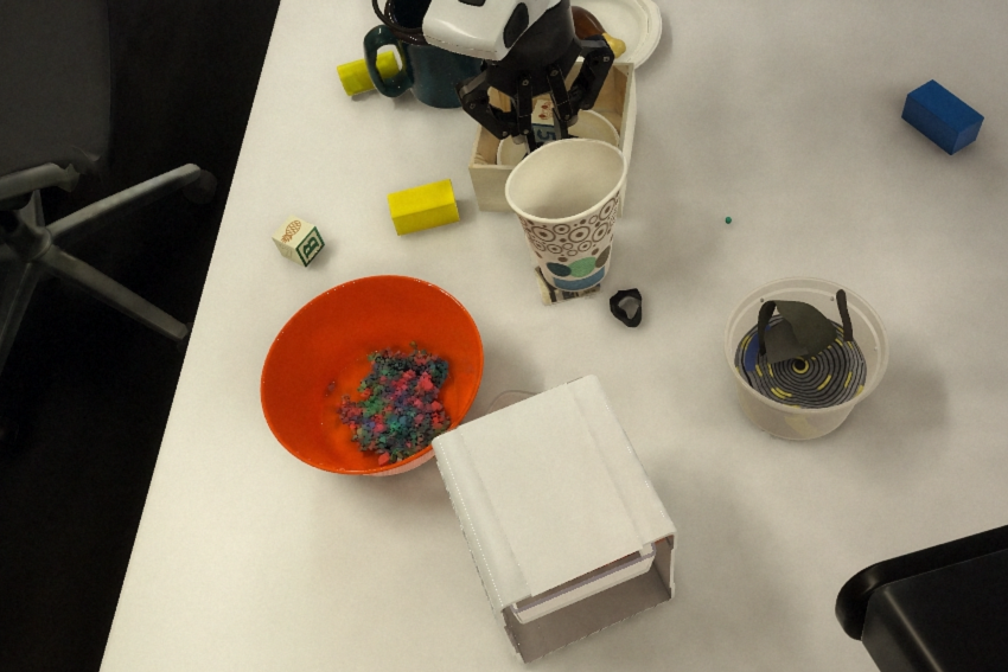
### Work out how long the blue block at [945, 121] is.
Estimated 69 mm.

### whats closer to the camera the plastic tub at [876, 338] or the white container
That's the white container.

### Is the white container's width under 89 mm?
no

